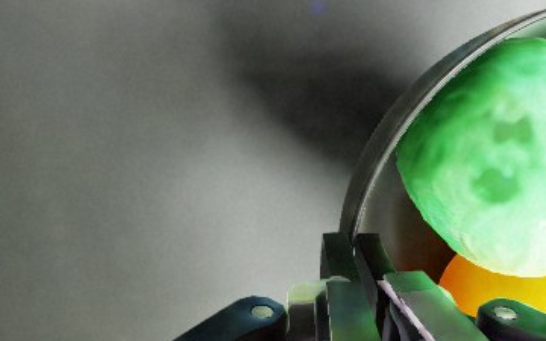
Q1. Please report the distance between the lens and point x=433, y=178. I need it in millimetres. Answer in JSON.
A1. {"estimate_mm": 172}

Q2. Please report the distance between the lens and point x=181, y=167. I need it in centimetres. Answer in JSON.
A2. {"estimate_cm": 26.7}

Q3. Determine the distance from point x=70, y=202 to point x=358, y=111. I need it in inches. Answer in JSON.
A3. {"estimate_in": 5.6}

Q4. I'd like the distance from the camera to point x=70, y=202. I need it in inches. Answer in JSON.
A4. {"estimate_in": 10.3}

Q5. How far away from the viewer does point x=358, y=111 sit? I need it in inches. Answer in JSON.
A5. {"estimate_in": 10.8}

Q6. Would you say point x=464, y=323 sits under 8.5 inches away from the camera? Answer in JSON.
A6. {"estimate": true}

